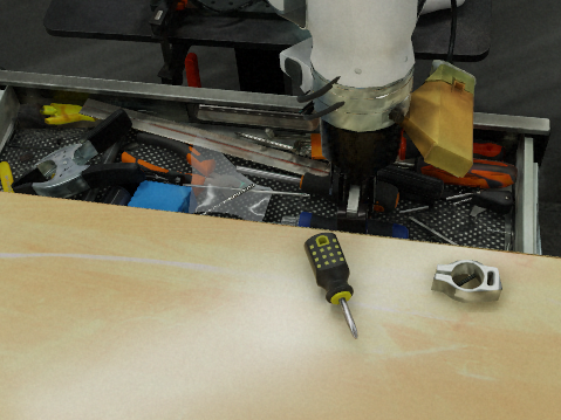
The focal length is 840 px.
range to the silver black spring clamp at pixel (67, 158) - 93 cm.
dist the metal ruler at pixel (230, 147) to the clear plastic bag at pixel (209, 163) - 4 cm.
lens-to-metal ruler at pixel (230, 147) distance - 96 cm.
